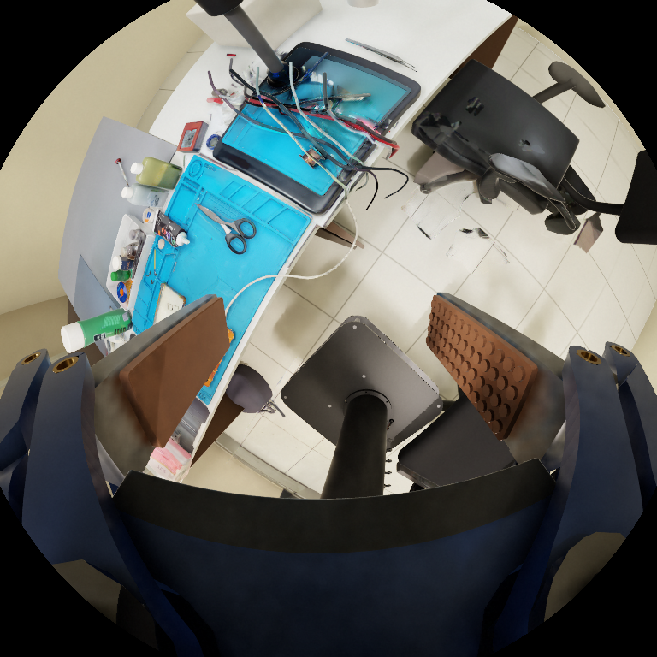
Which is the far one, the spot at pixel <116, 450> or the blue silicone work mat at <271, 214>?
the blue silicone work mat at <271, 214>
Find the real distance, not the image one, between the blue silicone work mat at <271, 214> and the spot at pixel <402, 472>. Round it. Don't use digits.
ninety-six centimetres
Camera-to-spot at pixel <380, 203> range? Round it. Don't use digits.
one hundred seven centimetres
